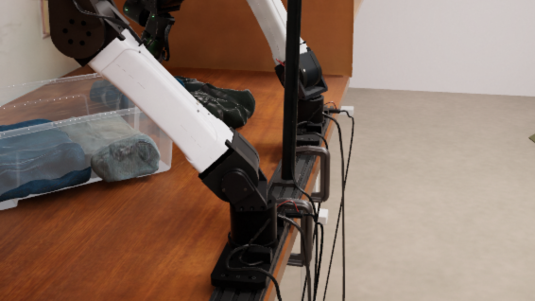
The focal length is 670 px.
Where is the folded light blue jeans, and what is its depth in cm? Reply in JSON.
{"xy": [145, 153], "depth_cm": 118.7}
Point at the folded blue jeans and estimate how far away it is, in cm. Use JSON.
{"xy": [25, 191], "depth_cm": 107.8}
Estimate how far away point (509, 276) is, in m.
2.26
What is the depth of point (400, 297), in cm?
213.9
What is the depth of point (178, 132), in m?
0.84
